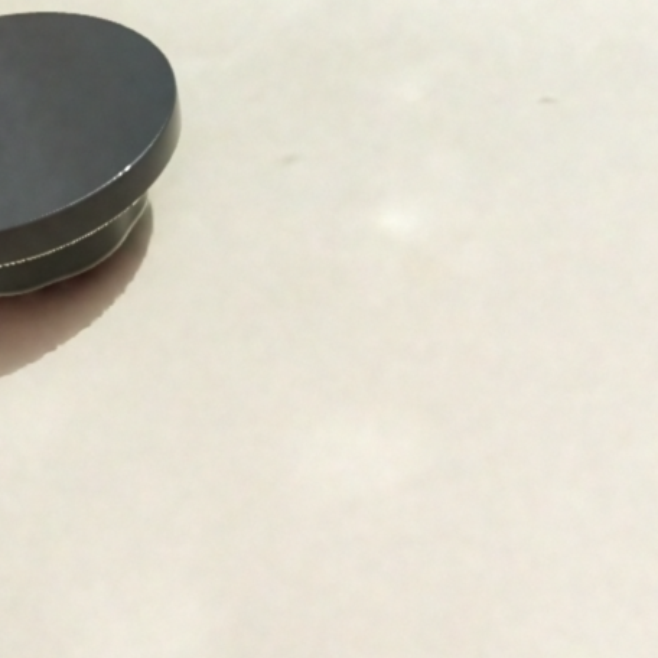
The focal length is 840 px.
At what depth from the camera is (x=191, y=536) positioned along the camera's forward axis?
102mm

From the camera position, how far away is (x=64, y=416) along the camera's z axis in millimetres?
112

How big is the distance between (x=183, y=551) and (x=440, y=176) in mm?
71

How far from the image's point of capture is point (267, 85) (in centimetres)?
15.4

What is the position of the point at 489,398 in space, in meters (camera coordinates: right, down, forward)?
(0.021, 0.008, 0.111)

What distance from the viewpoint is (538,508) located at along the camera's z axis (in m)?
0.102

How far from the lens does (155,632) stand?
9.5 cm

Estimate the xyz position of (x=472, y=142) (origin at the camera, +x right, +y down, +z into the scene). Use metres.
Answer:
(0.025, -0.033, 0.142)

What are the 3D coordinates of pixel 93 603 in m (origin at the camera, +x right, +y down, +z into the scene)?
(-0.026, 0.029, 0.097)

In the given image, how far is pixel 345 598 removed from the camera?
9.7 centimetres

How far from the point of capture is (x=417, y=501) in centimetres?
10.3

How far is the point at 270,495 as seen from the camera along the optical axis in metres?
0.104

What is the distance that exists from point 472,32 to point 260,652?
121mm

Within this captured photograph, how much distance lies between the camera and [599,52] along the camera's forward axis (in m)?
0.157

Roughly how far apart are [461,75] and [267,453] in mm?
85
